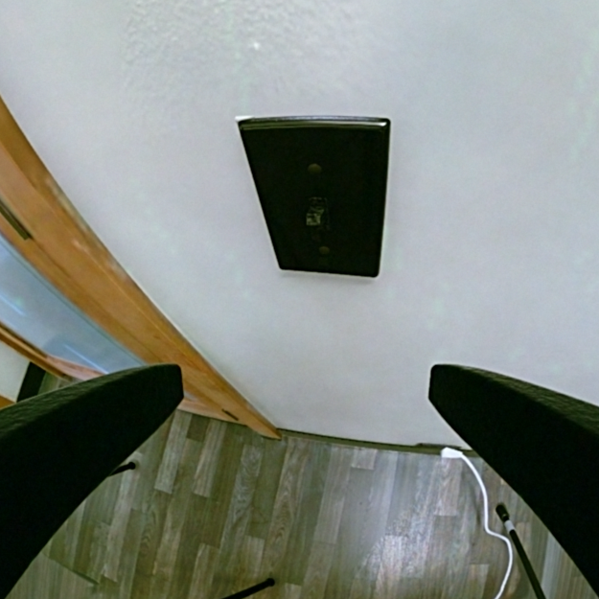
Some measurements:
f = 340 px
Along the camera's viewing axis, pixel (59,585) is 28.0 in out.
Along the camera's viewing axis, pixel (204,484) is 36.0 in out.
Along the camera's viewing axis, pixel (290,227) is 7.6 in out.
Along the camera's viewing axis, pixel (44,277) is 13.6 in out.
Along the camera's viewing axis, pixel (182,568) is 30.2 in out.
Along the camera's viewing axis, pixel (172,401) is 3.8 in out.
